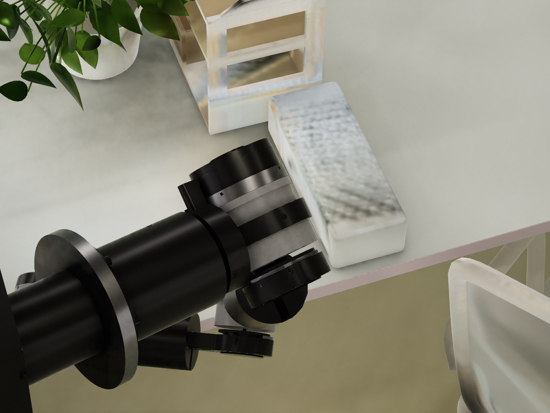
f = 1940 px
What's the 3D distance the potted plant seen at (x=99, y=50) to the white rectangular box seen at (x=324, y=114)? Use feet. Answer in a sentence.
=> My estimate is 1.2 ft.
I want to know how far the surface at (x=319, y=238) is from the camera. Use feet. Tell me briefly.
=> Approximately 9.1 ft.
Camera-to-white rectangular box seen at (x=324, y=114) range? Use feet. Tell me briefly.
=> Somewhere near 9.3 ft.
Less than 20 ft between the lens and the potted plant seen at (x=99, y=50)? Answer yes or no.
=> Yes.
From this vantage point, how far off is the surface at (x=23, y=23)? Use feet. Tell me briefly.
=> Somewhere near 9.1 ft.
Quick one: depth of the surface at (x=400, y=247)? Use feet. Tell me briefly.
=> 9.0 ft.
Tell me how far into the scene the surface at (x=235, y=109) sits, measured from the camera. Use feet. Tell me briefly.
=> Maybe 9.4 ft.
